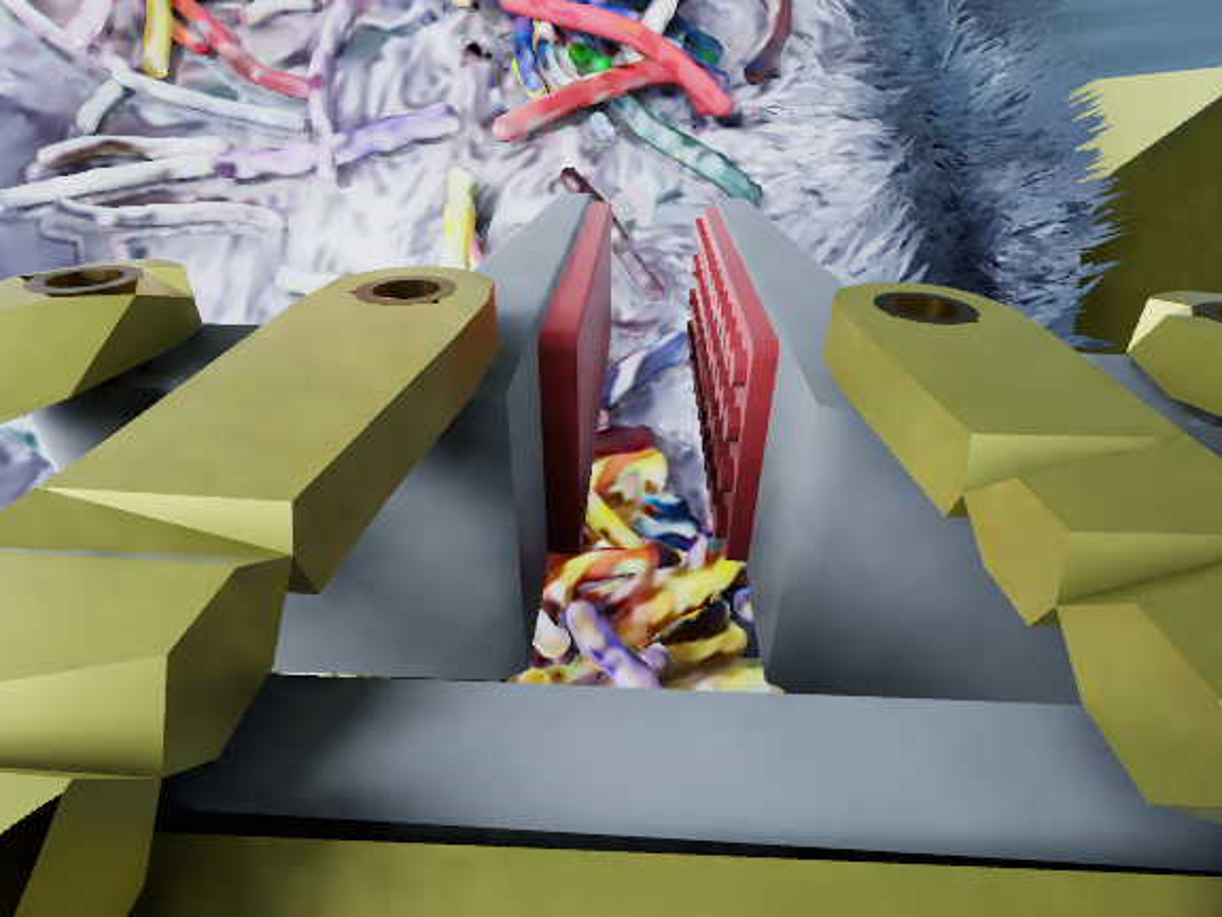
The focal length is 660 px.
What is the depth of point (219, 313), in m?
0.20
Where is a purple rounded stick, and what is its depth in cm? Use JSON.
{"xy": [620, 659], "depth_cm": 16.0}
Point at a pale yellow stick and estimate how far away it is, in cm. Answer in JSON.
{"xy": [463, 179], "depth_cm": 19.3}
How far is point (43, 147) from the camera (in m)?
0.21
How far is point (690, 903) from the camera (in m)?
0.02
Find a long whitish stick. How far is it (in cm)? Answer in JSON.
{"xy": [172, 215], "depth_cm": 20.1}
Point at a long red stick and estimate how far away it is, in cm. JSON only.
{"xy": [544, 109], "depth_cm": 19.7}
